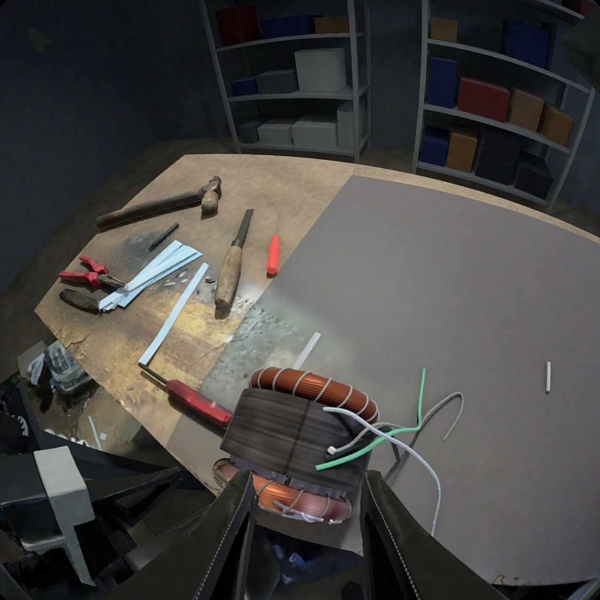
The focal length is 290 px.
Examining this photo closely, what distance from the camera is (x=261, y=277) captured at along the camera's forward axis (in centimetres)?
37.7

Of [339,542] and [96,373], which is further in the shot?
[96,373]

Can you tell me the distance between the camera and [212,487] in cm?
22.9

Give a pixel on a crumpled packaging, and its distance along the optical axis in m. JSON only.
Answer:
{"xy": [37, 364], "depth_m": 0.902}

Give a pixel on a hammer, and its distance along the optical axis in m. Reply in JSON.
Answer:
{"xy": [207, 197], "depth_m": 0.462}

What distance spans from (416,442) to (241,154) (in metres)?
0.661

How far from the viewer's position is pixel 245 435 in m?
0.164

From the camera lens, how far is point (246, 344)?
0.320 meters

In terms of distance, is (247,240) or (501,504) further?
(247,240)

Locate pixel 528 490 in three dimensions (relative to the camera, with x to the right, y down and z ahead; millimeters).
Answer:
(227, 189, 179)

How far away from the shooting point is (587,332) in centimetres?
25.9

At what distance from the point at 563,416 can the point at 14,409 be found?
0.748 m

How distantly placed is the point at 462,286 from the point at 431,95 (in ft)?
5.295

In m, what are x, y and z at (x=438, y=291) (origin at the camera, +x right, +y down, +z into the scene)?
(0.171, -0.011, 0.332)

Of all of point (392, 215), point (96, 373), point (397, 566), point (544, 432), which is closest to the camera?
point (397, 566)

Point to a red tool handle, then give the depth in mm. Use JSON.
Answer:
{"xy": [184, 396], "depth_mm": 269}

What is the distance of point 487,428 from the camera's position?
22.8 cm

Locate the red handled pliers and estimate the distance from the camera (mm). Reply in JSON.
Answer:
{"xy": [101, 274], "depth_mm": 407}

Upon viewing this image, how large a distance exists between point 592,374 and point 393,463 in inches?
11.56

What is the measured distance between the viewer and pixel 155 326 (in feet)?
1.150

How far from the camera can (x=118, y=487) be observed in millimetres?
141

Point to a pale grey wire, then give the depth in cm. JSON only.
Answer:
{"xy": [377, 432], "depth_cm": 15.5}
